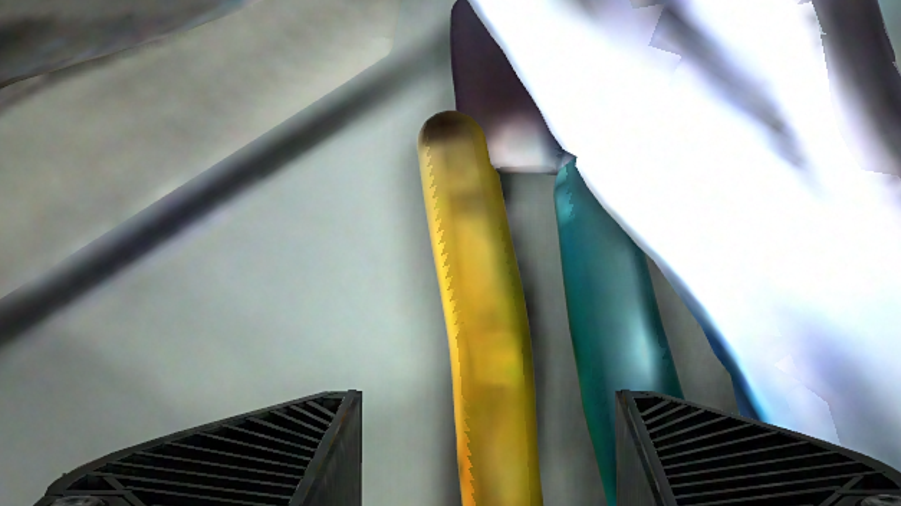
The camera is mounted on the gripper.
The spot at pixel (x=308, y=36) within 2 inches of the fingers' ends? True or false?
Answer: False
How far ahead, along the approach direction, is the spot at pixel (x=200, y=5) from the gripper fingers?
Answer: 1.8 inches
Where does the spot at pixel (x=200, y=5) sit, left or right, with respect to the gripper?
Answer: Left
